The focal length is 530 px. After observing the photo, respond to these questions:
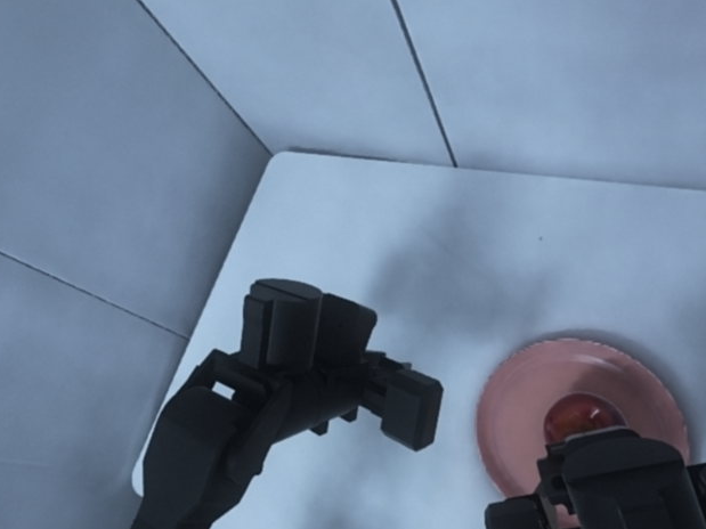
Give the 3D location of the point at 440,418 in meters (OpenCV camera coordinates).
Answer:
(0.104, 0.187, 0.648)

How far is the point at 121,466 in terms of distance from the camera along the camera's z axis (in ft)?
2.543

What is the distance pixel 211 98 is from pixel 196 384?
2.003 feet

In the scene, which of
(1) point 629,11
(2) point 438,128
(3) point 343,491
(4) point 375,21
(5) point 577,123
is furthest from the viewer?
(2) point 438,128

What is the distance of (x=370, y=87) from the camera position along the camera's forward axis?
68.2 centimetres

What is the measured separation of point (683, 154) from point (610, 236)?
116 millimetres

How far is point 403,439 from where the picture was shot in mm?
454

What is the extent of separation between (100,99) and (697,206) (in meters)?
0.748

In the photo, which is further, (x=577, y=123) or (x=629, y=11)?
(x=577, y=123)

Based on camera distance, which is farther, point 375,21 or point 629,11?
point 375,21

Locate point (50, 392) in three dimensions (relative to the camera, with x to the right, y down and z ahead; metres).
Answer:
(-0.393, 0.167, 0.655)

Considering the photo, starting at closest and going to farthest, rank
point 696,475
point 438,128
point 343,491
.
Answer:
point 696,475
point 343,491
point 438,128

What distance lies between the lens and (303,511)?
2.170ft

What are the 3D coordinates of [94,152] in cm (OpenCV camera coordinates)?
(-34.5, -14.9, 67.5)

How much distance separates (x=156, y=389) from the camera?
2.706ft

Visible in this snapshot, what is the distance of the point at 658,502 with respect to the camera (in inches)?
9.81

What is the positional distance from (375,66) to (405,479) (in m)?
0.495

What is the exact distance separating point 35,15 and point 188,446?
54.3cm

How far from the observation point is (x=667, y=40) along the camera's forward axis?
47.5 cm

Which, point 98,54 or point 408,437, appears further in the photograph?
point 98,54

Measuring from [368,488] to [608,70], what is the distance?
52.5 cm

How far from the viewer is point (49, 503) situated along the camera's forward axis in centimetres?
67.0

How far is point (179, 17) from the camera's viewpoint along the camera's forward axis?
713 millimetres
